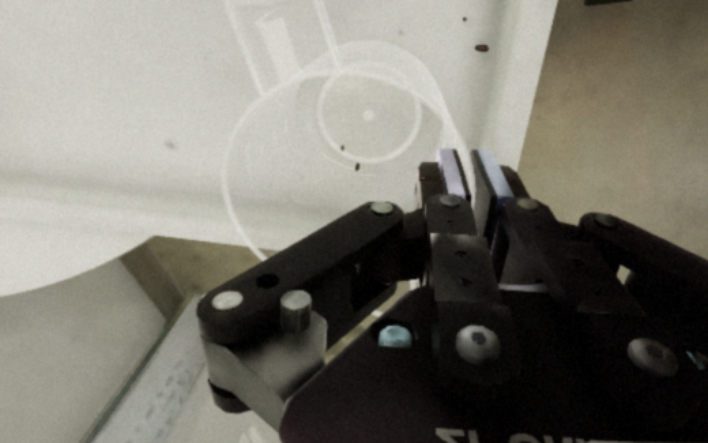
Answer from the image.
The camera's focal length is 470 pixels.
distance camera point (464,52)
[centimeters] Leave out the unit.
20.9
Where along the depth axis is point (112,335), counting from the camera in centimeters? Leave out the unit.
105.1
Estimate how far from the lens point (165,55) is. [centimeters] Leave out the unit.
22.6
What distance is point (641,12) from the camera at in centimeters? Leave out the unit.
83.0
How far back from the lens is point (421,356) in centimeters? Leave out the unit.
8.1
